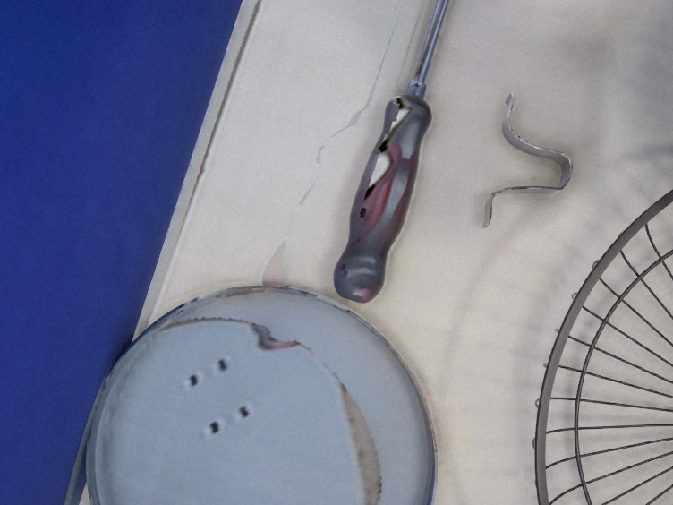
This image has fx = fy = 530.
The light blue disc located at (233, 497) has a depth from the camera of 306 mm.
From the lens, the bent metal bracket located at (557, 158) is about 294 mm away.
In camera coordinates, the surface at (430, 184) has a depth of 309 mm.
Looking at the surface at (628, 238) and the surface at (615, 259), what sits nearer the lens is the surface at (628, 238).
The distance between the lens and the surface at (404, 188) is 283 mm.
